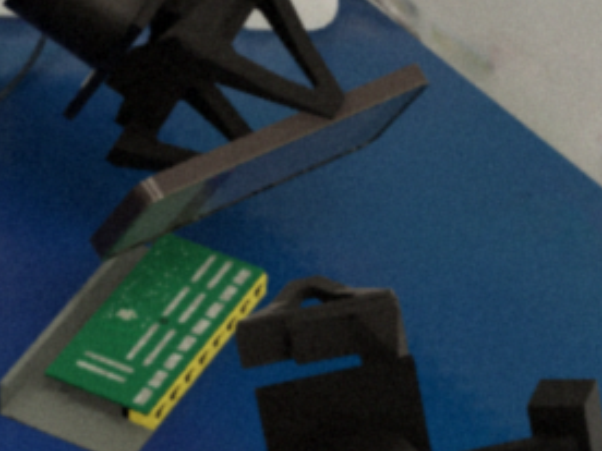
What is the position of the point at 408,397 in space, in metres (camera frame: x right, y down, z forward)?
(0.043, 0.069, 1.550)

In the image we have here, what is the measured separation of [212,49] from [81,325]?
0.182 m

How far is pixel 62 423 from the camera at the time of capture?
71.16 inches

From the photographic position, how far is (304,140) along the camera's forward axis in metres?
1.788

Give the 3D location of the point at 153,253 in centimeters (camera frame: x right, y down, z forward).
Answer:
(-7.2, 1.4, 188.2)

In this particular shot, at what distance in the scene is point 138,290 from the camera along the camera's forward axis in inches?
73.25

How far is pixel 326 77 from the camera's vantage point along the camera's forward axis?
5.859 feet

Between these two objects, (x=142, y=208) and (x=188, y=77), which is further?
(x=188, y=77)

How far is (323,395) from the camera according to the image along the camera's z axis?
154.5 centimetres

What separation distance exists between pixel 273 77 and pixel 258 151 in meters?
0.036

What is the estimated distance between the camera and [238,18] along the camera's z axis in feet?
5.812

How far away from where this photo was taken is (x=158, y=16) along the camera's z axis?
181.9 cm

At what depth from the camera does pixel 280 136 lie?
1.771m

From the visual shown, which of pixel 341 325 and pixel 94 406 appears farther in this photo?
pixel 94 406

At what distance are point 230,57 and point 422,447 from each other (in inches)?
10.59

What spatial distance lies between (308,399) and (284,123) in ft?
0.845
